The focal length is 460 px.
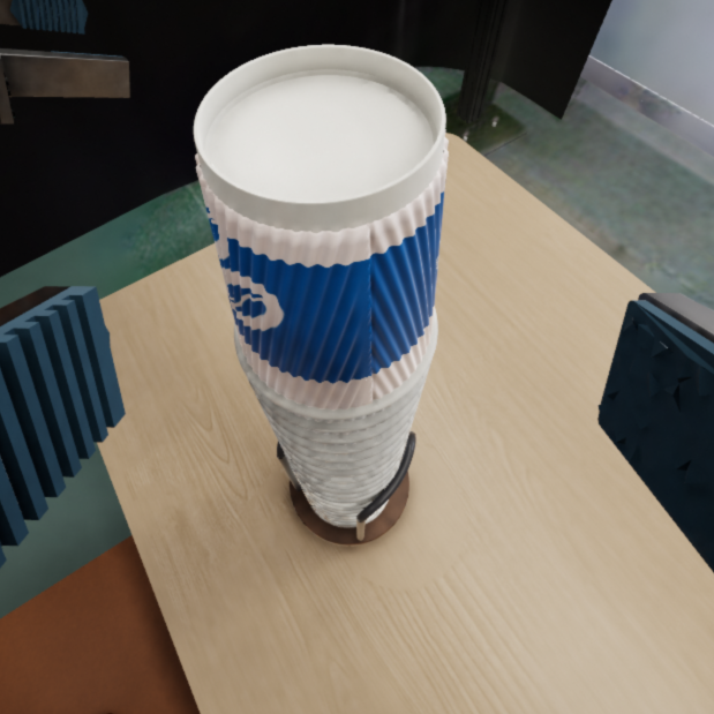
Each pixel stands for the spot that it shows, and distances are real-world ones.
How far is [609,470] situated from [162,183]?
56.73 inches

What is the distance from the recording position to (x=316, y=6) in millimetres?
1247

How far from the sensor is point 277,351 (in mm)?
136

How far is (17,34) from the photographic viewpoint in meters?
0.92

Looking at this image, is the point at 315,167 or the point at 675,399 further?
the point at 315,167

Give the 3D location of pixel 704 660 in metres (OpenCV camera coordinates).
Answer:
(0.265, 0.231, 0.383)

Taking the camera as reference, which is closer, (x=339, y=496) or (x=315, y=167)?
(x=315, y=167)

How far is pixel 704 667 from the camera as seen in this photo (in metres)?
0.38

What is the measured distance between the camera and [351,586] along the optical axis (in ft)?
1.32

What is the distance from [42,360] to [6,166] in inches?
55.16

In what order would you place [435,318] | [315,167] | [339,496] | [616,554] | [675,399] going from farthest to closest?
[616,554] > [339,496] > [435,318] > [315,167] > [675,399]

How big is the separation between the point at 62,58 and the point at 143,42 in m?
1.07

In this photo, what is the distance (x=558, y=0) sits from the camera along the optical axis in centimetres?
136.7

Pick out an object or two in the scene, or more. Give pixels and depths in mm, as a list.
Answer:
- cup holder [327, 533]: 410 mm

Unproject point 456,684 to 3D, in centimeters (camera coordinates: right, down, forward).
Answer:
(7.5, 24.8, 37.4)

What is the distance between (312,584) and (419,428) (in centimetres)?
16.8

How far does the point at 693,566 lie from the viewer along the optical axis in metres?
0.41

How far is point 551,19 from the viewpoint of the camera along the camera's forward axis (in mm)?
1416
